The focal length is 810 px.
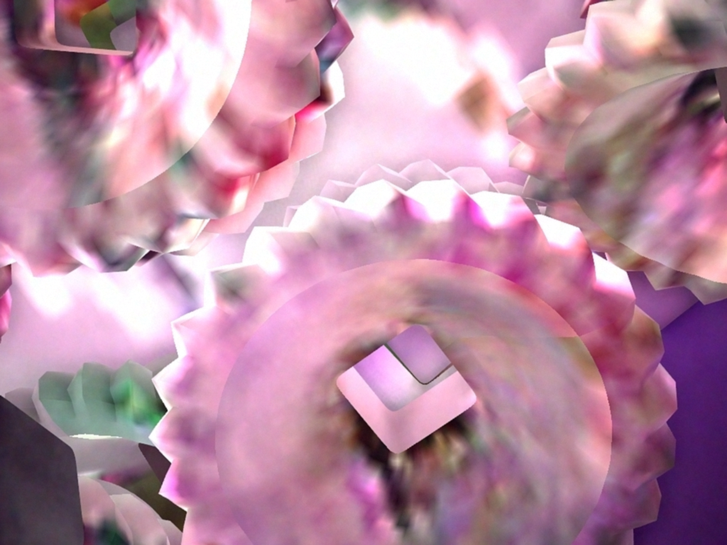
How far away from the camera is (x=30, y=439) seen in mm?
72

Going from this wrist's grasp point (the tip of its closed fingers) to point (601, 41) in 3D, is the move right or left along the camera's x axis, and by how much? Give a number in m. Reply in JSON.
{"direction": "right", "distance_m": 0.018}

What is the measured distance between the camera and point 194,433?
0.093 metres

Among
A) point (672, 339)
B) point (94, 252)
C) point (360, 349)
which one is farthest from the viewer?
point (672, 339)

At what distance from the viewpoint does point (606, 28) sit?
8.2 centimetres

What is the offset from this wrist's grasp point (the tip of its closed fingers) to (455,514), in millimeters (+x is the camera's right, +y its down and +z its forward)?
(5, 8, 21)

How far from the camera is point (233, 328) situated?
0.090 m

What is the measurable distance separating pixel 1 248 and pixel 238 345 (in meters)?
0.028

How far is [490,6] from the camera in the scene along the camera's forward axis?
0.133 metres

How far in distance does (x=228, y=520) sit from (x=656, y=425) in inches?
2.01

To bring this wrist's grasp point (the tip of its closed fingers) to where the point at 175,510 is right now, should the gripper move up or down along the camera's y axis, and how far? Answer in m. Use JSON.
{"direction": "down", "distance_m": 0.019}

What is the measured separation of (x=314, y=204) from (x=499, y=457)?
0.141 ft

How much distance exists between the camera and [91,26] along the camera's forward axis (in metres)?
0.123

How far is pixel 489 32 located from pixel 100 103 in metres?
0.068

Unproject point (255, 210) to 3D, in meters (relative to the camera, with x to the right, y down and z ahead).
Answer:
(-0.015, -0.008, 0.109)

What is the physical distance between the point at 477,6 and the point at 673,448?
0.076 meters

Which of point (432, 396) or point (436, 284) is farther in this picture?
point (432, 396)

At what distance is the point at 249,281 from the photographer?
8.8 centimetres

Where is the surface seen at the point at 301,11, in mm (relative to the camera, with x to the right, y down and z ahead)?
(-6, -26, 80)

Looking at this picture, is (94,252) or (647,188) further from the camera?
(647,188)

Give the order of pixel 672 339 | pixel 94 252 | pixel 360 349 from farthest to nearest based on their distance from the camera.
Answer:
pixel 672 339, pixel 360 349, pixel 94 252

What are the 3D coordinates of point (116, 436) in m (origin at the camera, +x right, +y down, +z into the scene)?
(-0.034, 0.023, 0.113)

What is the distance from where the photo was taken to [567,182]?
10.7 centimetres

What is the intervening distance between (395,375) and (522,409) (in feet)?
0.131

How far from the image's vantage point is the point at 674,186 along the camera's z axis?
11.3 centimetres

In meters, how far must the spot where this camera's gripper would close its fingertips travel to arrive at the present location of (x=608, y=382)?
0.024

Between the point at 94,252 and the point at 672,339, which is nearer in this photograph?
the point at 94,252
